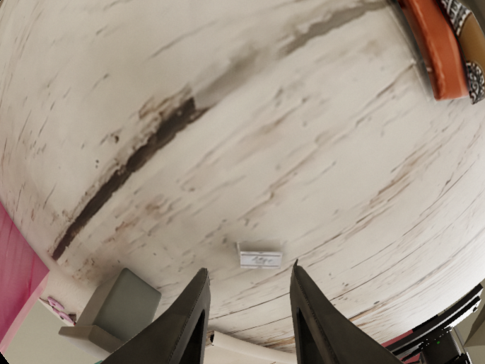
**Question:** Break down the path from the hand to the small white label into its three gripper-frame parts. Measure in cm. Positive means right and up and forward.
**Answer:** -0.2, 0.1, 1.1

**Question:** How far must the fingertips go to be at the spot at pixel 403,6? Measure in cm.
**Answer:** 13.7

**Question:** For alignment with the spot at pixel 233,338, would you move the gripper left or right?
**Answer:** left

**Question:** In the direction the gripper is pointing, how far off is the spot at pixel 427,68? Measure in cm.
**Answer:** 0.8

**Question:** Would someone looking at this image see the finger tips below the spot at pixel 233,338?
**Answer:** no

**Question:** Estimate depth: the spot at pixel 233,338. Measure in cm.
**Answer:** 14.4

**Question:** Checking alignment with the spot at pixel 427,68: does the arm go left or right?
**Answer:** right

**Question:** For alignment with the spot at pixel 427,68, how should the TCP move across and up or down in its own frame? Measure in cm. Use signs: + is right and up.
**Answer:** 7.3, 9.9

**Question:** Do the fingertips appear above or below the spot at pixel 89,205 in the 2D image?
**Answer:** below

